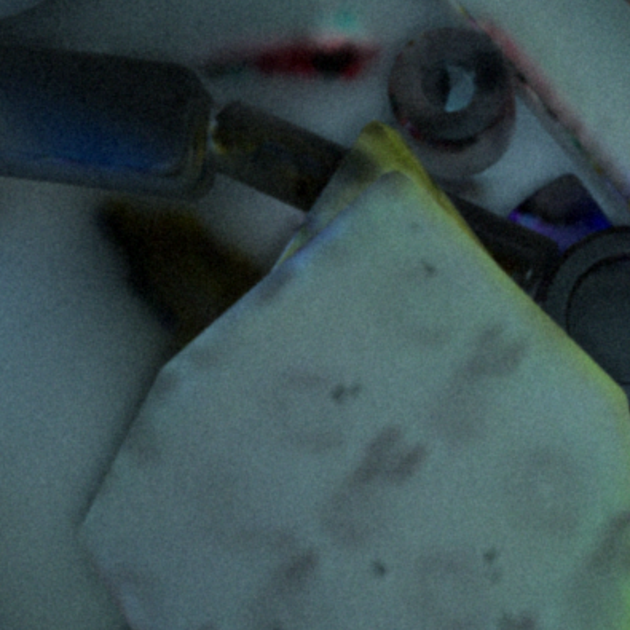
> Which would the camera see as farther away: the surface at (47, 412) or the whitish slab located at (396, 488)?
surface at (47, 412)
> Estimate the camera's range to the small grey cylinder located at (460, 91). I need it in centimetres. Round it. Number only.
20
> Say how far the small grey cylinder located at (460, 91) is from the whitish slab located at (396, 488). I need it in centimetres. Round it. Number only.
5
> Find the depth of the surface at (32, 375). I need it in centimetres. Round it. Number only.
22
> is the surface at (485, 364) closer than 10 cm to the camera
no
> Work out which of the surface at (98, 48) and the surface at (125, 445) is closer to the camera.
surface at (125, 445)
